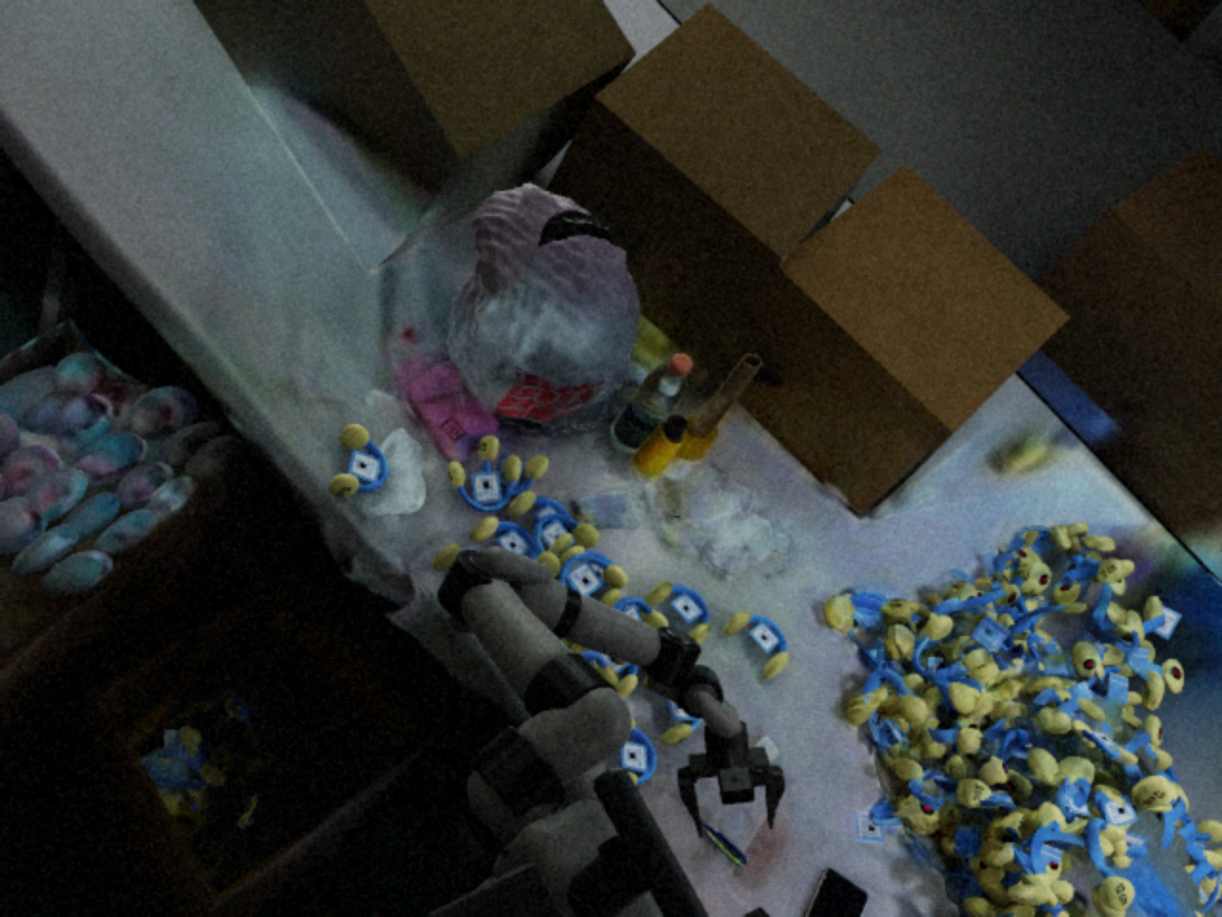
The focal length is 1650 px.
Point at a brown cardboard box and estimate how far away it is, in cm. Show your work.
Position in the image: (911, 279)
Edges: (776, 439), (981, 234)
Size in the image = √((981 − 776)² + (439 − 234)²) = 290 px
Actual size ≈ 48.7 cm
Depth = focal length × actual size ÷ size in the image = 1650 × 48.7 ÷ 290 = 277.1 cm
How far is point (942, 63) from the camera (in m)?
3.484
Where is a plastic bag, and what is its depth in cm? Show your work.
Position in the image: (533, 310)
Edges: (521, 425), (571, 200)
Size in the image = √((571 − 521)² + (425 − 200)²) = 230 px
Actual size ≈ 36.3 cm
Depth = focal length × actual size ÷ size in the image = 1650 × 36.3 ÷ 230 = 260.4 cm
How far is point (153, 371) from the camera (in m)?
3.206
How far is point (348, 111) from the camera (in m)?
2.644
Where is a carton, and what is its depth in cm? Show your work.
Position in the image: (703, 182)
Edges: (609, 84), (786, 256)
Size in the image = √((786 − 609)² + (256 − 84)²) = 247 px
Actual size ≈ 39.4 cm
Depth = focal length × actual size ÷ size in the image = 1650 × 39.4 ÷ 247 = 263.2 cm
